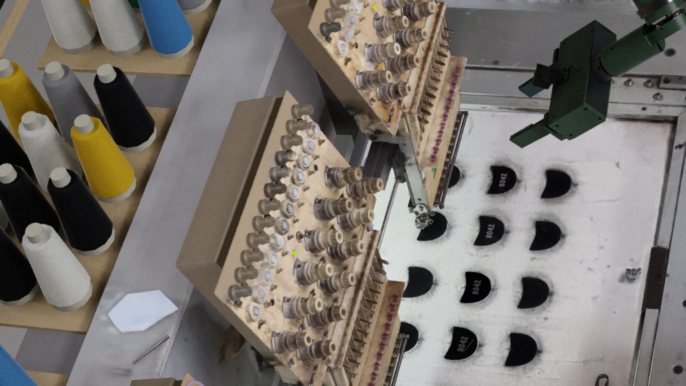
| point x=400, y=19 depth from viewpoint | 210 centimeters |
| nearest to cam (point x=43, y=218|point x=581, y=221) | Point x=43, y=218 |
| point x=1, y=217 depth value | 195 centimeters |
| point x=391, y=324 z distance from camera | 207 centimeters |
